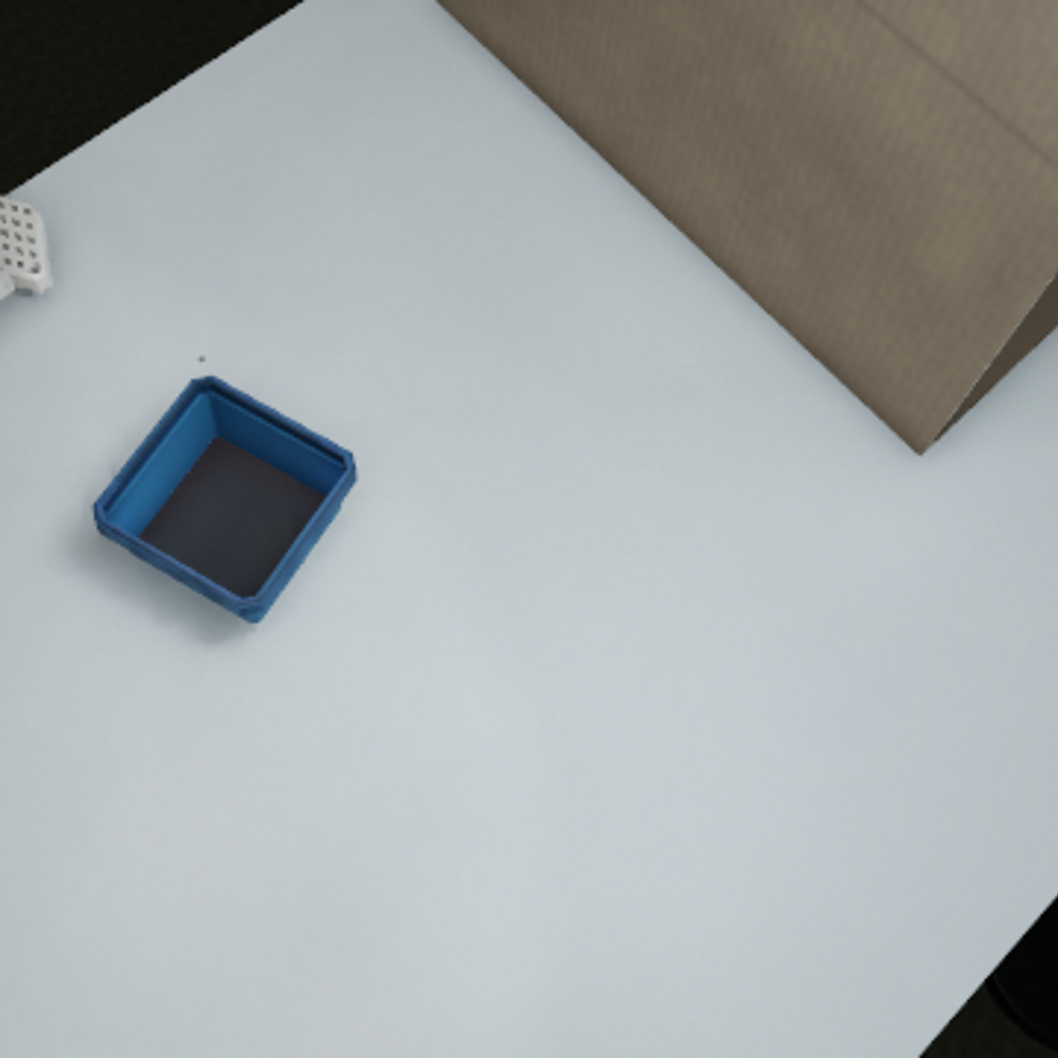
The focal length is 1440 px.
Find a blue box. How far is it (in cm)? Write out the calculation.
Position in the image: (221, 456)
Endpoints: (144, 438), (311, 549)
Apparent size = sqrt((311 - 144)**2 + (549 - 438)**2) = 201 px
True size ~ 11.6 cm
Distance = focal length * true size / apparent size = 1440 * 11.6 / 201 = 83.1 cm
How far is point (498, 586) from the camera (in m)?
0.85
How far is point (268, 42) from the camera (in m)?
1.01
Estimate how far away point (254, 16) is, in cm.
197.6
